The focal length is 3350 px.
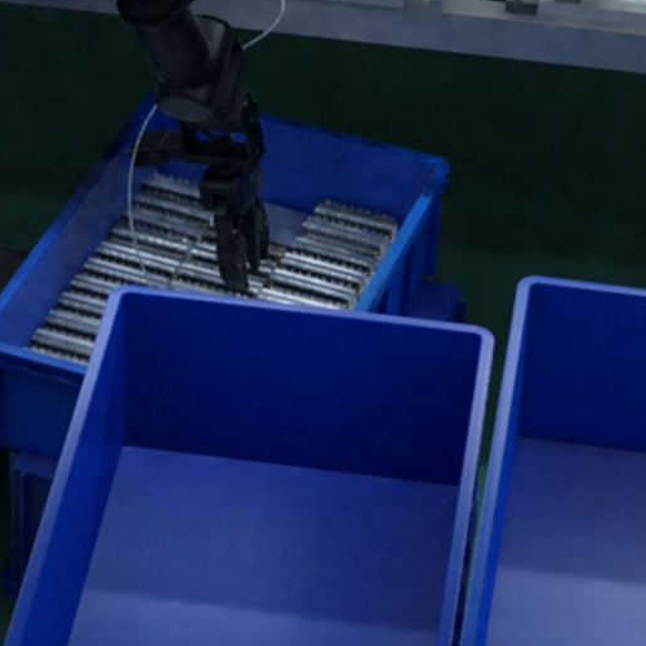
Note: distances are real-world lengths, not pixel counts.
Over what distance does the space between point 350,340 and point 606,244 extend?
145.5 centimetres

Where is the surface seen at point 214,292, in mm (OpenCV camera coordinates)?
(-141, -39, 4342)

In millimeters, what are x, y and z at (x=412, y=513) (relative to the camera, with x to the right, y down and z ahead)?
(96, 204, 3590)

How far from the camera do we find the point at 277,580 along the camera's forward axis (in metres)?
3.497

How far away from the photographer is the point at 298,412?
3596mm

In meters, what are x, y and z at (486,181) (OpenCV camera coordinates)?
(0.245, -0.213, 5.036)

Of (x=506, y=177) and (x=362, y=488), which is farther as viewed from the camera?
(x=506, y=177)

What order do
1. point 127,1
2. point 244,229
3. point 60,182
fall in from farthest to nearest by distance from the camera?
point 60,182
point 244,229
point 127,1

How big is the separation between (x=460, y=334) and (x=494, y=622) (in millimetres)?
302

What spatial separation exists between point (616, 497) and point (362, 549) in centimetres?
29.1

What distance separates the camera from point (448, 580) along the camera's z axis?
3.199m

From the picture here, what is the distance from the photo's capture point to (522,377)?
3642mm

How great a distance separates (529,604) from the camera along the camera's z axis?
3.483m

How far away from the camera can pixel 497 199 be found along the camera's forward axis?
5.001m

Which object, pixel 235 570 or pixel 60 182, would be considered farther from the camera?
pixel 60 182

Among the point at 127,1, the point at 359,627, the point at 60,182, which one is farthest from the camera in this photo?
the point at 60,182

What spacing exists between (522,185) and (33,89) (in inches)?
30.52

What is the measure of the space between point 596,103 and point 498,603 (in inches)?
73.27

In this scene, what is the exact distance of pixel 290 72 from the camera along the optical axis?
524.0 cm

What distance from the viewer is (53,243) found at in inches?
167.28

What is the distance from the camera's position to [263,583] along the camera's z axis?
349.3cm

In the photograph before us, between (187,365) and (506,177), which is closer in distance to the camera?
(187,365)

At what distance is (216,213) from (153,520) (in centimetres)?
77.0
